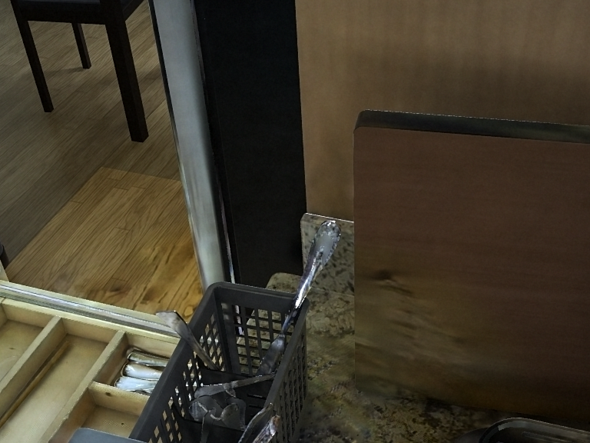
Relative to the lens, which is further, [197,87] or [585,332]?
[197,87]

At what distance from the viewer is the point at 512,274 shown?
0.628 metres

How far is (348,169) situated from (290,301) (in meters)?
0.173

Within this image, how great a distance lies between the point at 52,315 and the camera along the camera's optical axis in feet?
3.313

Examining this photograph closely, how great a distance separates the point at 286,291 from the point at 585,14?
1.506ft

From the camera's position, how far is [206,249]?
99.0 centimetres

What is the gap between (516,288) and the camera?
638mm

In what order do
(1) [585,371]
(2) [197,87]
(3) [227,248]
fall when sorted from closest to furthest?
(1) [585,371] < (2) [197,87] < (3) [227,248]

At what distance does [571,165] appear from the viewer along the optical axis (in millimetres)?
549

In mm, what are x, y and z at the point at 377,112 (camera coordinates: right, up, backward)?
(64, 85, -582)

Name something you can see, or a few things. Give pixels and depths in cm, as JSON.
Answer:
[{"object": "fridge door", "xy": [201, 192], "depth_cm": 92.7}, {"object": "gray plastic basket", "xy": [277, 301], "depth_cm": 69.4}, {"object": "silver utensil handle", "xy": [320, 248], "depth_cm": 65.3}]

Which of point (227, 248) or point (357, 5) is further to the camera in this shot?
point (227, 248)

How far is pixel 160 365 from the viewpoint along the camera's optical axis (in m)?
0.957

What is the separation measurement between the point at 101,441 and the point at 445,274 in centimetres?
31.6

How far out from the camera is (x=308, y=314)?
0.865 meters

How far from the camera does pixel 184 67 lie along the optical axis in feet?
2.683

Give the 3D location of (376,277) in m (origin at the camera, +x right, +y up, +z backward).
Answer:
(0.072, -0.050, -0.665)

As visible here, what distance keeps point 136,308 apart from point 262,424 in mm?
1658
